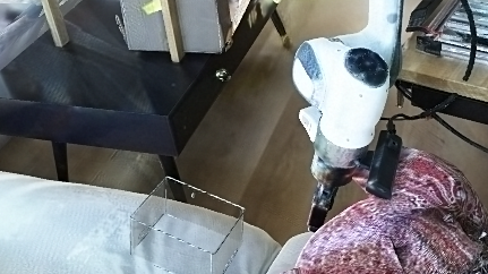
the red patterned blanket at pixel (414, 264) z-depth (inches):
36
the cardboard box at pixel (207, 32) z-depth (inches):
68
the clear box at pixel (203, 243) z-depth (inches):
45
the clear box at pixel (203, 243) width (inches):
9
